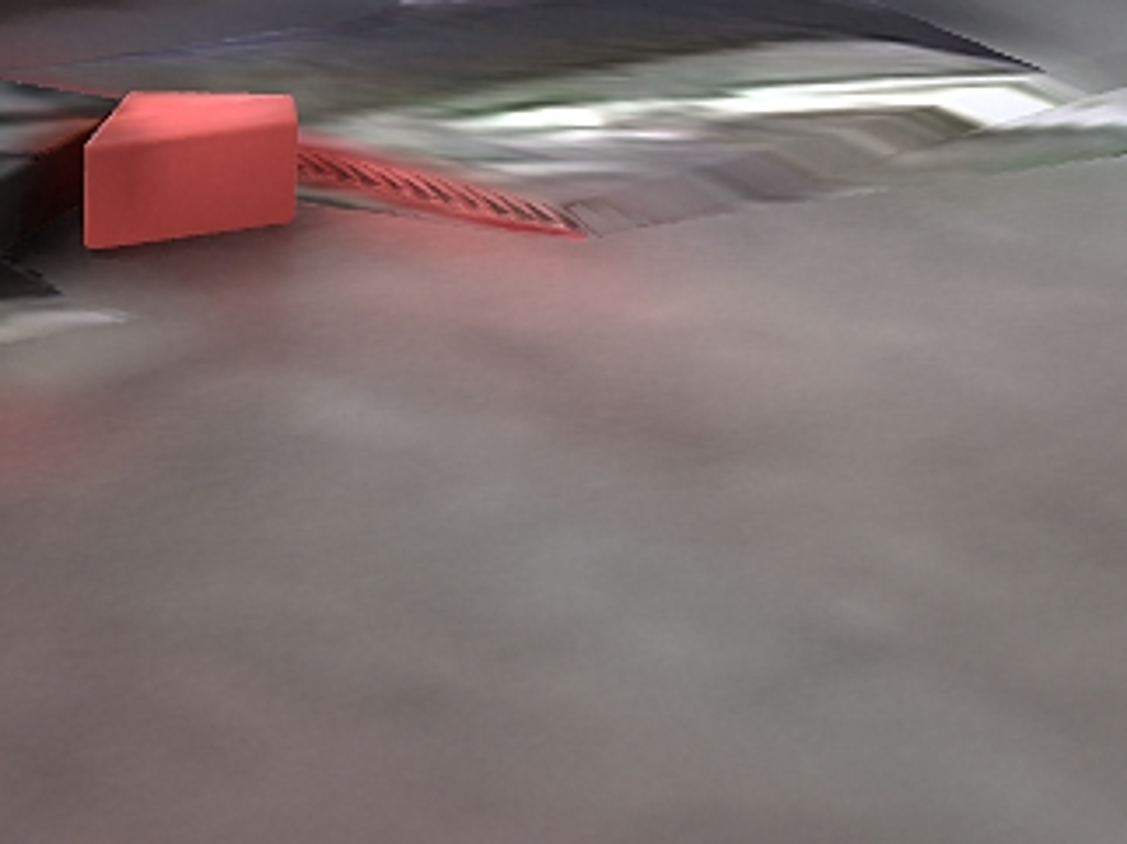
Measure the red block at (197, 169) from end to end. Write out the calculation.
Actual size ≈ 3.2 cm
Edges: (84, 169), (297, 169)
Size in the image = 297 − 84 = 213 px
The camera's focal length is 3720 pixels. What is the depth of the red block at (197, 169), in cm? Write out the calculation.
Distance from the camera = focal length × actual size / size in the image = 3720 × 3.2 / 213 = 55.9 cm
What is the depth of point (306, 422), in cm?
48.1
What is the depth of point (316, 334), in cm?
50.8
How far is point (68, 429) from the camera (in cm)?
47.4
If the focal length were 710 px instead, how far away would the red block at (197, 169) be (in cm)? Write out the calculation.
Distance from the camera = focal length × actual size / size in the image = 710 × 3.2 / 213 = 10.7 cm
